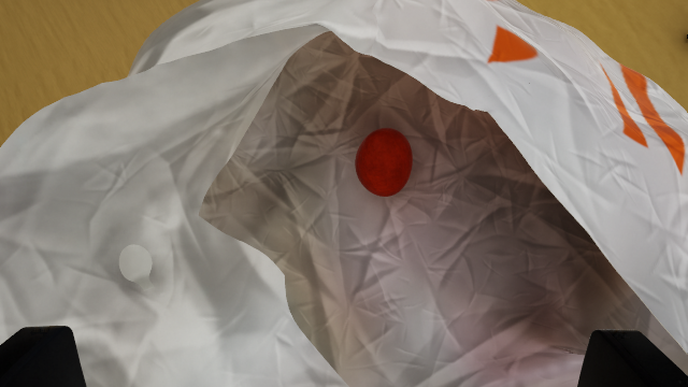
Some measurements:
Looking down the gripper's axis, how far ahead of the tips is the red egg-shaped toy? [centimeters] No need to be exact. 20
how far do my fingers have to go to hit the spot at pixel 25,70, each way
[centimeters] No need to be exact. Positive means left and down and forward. [+25, -4, +27]
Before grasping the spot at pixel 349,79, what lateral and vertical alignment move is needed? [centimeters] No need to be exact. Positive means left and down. [-1, -3]
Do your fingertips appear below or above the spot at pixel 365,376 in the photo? above
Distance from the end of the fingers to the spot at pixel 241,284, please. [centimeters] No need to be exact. 9
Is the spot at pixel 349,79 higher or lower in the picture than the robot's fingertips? higher
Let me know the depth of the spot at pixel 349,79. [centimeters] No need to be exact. 34
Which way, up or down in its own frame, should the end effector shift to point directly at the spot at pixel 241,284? down
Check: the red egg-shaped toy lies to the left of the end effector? nope
